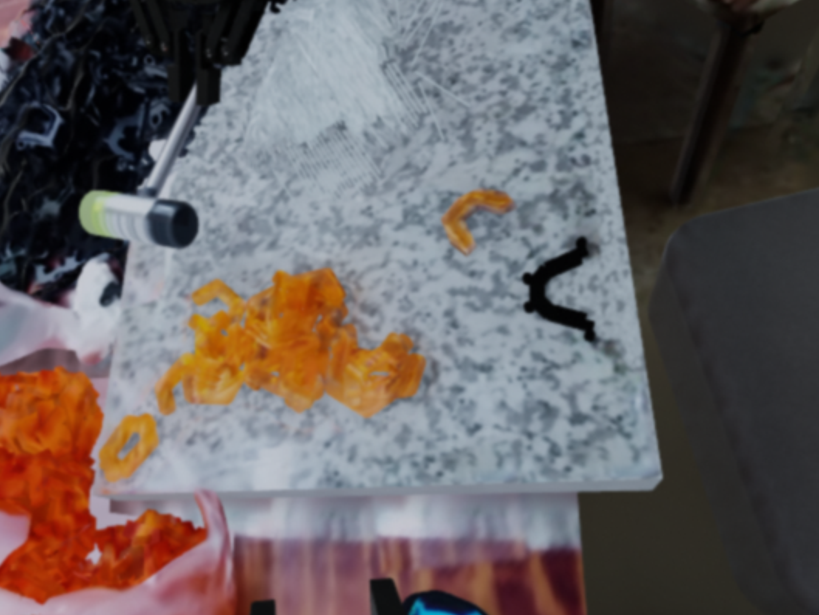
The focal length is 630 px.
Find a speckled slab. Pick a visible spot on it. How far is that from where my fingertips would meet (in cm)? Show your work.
Where the fingertips would meet: at (323, 611), depth: about 19.4 cm
Speckled slab: at (531, 405), depth: about 30.3 cm
Ahead = object depth - fingertip depth = 30.3 - 19.4 = 10.9 cm
Right of the fingertips: about 10.0 cm
Down from the fingertips: about -5.0 cm
Straight-line distance = sqrt(ahead^2 + right^2 + down^2) = sqrt(10.9^2 + 10.0^2 + (-5.0)^2) = 15.6 cm
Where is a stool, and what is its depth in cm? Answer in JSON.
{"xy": [692, 175], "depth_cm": 97.2}
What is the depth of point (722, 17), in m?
0.71
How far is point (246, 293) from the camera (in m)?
0.39
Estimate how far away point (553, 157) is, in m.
0.35
